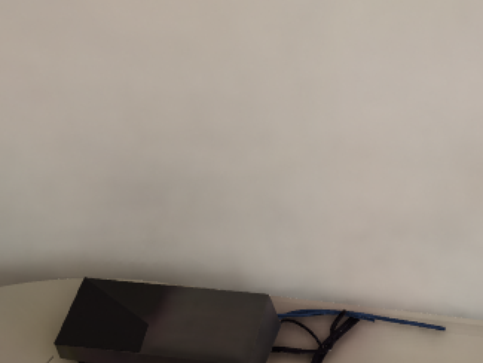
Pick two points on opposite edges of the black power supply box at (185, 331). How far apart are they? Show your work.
Actual span ≈ 27.1 cm
Edges: (68, 313), (273, 345)
Span in the image = sqrt((273 - 68)^2 + (345 - 313)^2) = 207 px
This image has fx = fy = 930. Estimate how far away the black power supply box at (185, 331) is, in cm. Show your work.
Depth = focal length * actual span / span in the image = 930 * 27.1 / 207 = 121.8 cm
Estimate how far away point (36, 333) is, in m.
1.257
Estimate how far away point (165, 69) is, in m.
1.016
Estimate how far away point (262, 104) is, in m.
1.022
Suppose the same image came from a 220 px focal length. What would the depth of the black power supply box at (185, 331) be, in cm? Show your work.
Depth = focal length * actual span / span in the image = 220 * 27.1 / 207 = 28.8 cm
